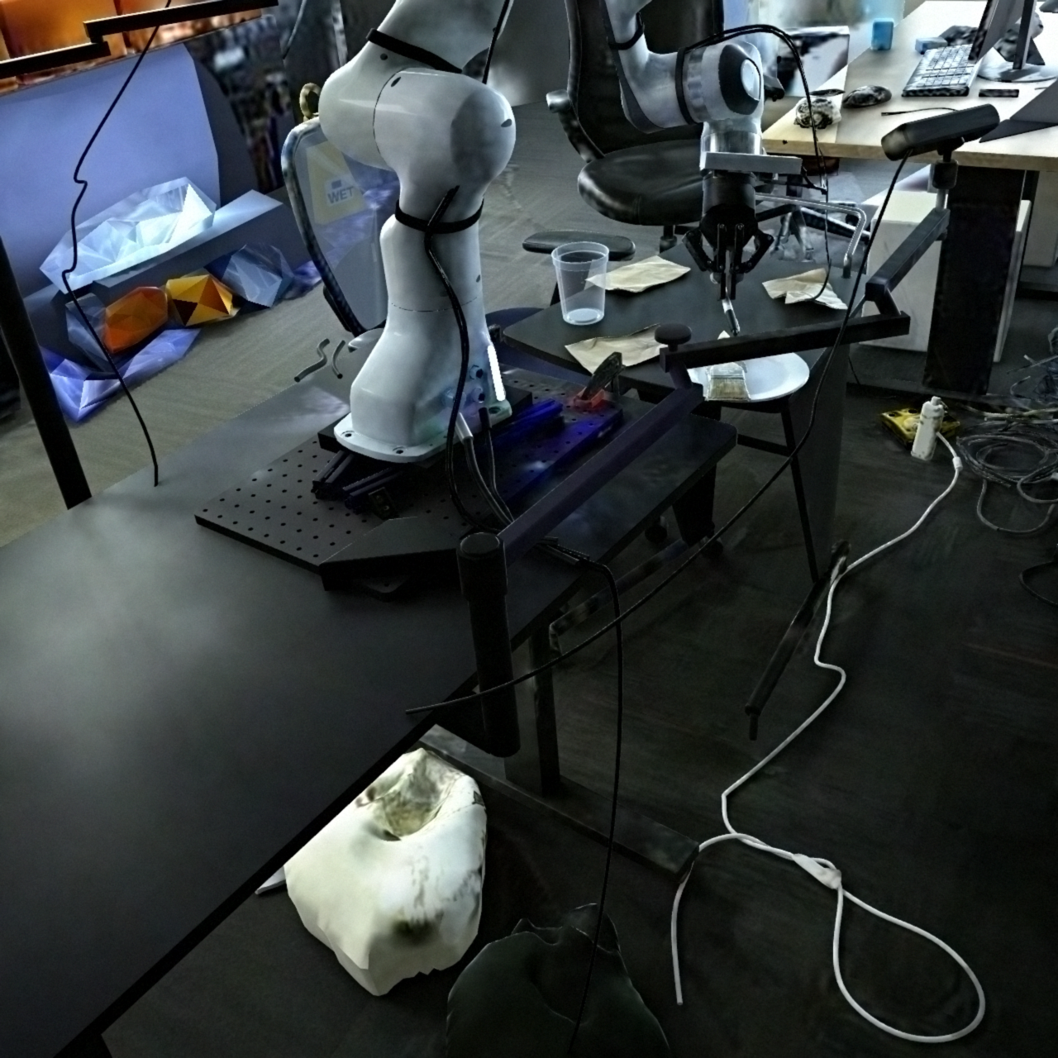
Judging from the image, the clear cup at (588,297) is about 14 cm long.
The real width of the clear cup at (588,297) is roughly 8 cm.
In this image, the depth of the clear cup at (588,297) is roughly 181 cm.
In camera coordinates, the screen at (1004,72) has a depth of 281 cm.
